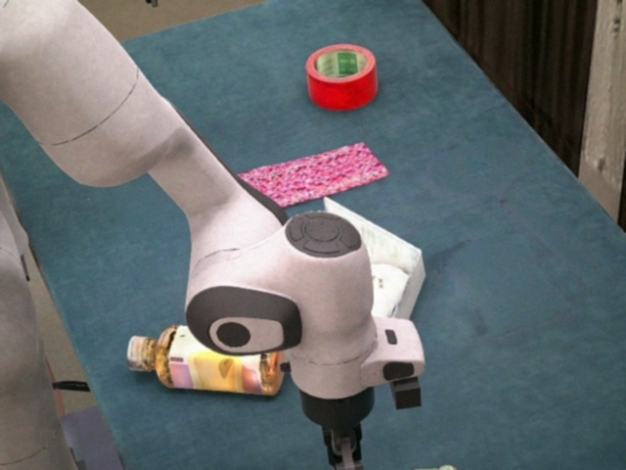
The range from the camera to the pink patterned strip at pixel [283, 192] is two hundred thirty-nine centimetres.
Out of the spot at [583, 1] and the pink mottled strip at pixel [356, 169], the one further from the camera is the spot at [583, 1].
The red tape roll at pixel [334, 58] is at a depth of two hundred fifty-eight centimetres.
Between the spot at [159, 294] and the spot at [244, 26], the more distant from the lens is the spot at [244, 26].
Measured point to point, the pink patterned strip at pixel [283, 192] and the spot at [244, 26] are forty-four centimetres apart.
